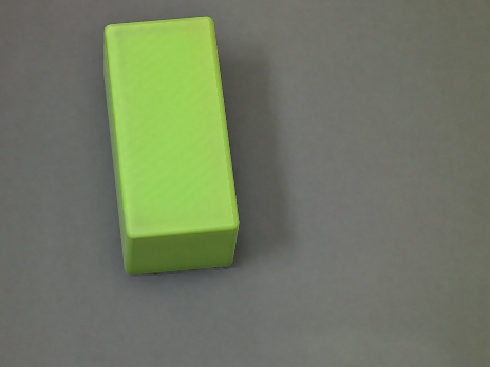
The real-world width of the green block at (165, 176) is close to 3 cm.
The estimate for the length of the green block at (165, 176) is 7 cm.
